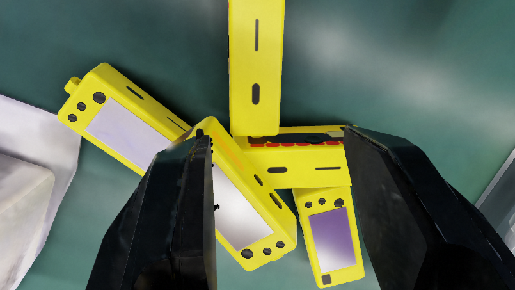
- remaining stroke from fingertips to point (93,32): 0.069 m.
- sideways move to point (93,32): Left: 0.069 m.
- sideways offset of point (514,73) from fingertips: Right: 0.122 m.
